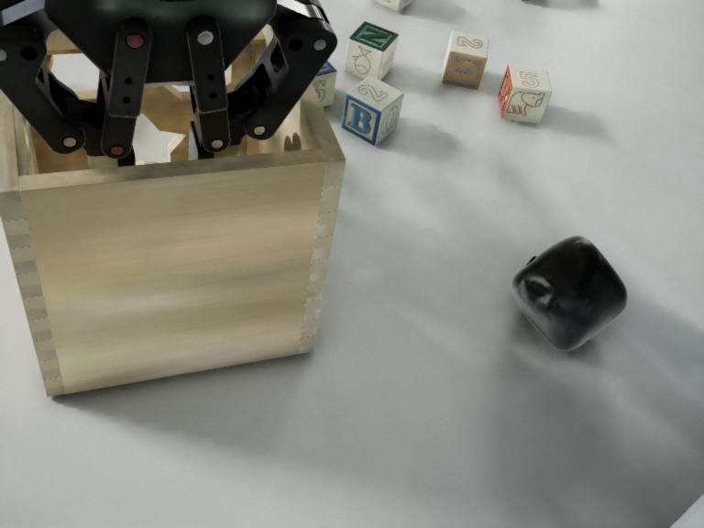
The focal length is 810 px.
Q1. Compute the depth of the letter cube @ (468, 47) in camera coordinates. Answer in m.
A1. 0.619 metres

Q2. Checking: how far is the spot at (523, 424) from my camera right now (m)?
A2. 0.435 metres

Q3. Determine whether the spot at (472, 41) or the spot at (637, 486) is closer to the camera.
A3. The spot at (637, 486)

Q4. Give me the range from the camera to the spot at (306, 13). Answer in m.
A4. 0.323 metres

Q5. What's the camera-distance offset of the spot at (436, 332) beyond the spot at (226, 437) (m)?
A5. 0.063 metres

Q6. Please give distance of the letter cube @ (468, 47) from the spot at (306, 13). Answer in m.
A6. 0.322 metres

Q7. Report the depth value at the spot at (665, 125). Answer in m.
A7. 0.640 metres

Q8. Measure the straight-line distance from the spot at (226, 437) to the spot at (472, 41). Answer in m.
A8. 0.374 metres

